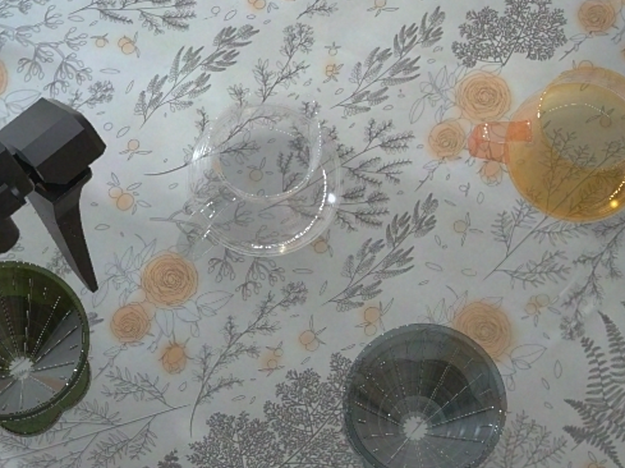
camera depth of the amber glass carafe @ (593,128) = 1.48 m
the dark grey dripper @ (442,460) camera distance = 1.36 m
sensor-to-clear glass vessel @ (258,154) distance = 1.47 m
